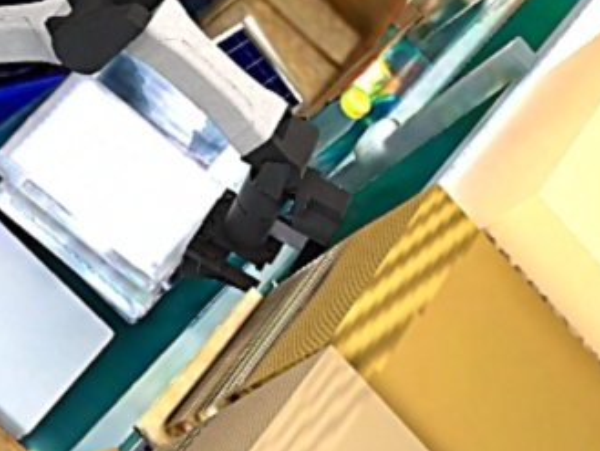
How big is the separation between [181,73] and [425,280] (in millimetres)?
466

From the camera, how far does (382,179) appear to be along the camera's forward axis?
188.8cm

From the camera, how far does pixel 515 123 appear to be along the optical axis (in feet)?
4.050

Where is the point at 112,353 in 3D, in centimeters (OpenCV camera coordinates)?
(-24.4, 16.6, 144.4)

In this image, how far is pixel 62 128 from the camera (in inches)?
54.73

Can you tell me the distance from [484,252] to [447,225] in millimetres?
39

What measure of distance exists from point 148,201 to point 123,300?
0.129 meters

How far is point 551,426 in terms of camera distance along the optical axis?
0.865 metres

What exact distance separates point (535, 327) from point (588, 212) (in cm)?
10.1

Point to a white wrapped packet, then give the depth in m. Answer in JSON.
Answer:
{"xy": [108, 143], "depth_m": 1.420}

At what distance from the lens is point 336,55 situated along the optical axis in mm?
1929

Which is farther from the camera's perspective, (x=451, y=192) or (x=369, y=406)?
(x=451, y=192)

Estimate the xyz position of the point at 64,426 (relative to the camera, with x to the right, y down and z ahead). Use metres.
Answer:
(-0.290, 0.248, 1.363)

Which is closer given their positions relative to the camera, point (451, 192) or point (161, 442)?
point (161, 442)

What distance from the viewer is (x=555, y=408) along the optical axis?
0.876 metres

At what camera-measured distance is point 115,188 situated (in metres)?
1.397

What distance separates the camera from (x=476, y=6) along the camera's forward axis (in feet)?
7.303
